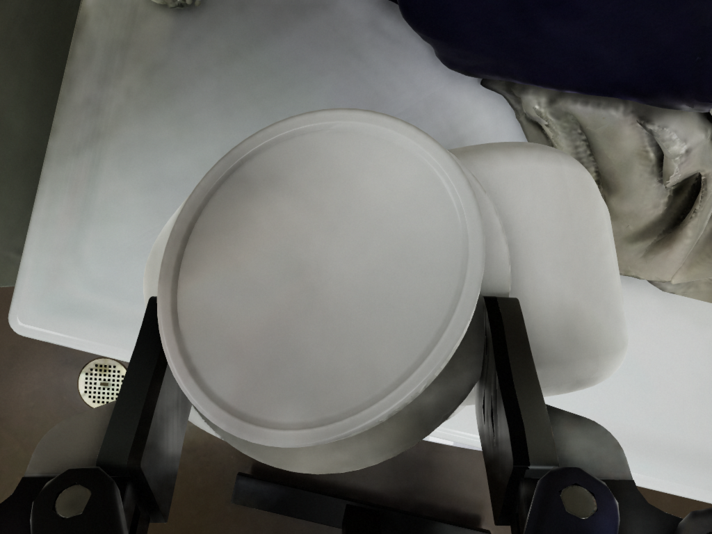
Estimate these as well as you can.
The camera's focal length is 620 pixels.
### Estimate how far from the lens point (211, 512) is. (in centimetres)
Its depth is about 153.2 cm.

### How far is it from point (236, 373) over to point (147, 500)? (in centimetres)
I'd say 2.9 cm.

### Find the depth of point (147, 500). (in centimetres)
10.3 cm from the camera.

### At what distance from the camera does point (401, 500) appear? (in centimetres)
It's about 153.1 cm away.

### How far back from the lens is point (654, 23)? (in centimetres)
31.5 cm from the camera.

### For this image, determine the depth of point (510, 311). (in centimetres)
Around 11.9 cm.

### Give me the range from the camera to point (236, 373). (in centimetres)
The depth is 9.5 cm.

